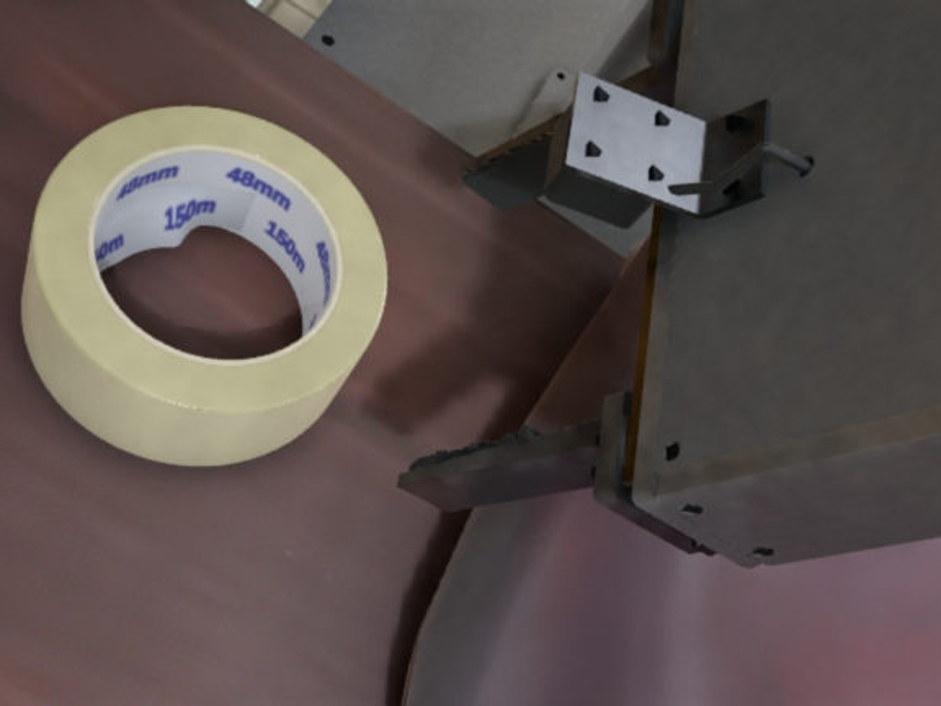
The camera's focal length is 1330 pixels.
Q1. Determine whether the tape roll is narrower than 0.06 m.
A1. nope

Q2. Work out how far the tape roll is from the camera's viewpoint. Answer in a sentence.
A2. The distance between the lens and the tape roll is 0.395 m.

